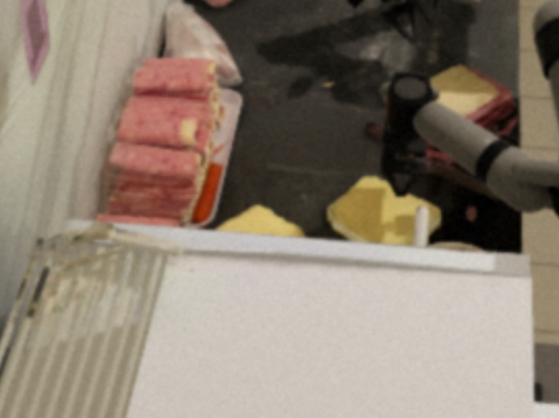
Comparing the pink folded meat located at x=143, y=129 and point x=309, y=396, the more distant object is the pink folded meat located at x=143, y=129.
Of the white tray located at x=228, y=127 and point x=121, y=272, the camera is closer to point x=121, y=272.
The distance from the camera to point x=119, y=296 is 1.49 metres.
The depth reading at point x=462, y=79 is 2.34 metres.
